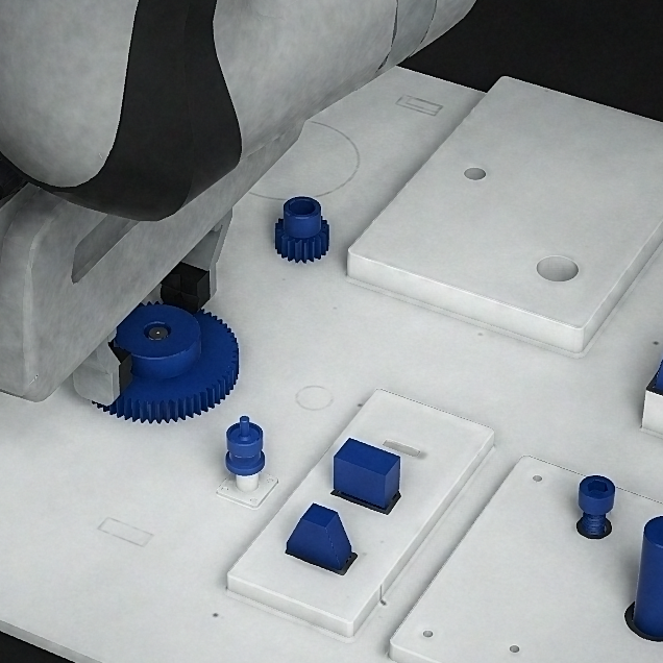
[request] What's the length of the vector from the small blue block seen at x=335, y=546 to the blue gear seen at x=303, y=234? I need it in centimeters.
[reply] Approximately 19.2 centimetres
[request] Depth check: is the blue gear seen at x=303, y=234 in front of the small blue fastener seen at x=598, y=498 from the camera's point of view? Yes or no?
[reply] No
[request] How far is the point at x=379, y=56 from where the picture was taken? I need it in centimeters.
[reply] Approximately 76.0 centimetres
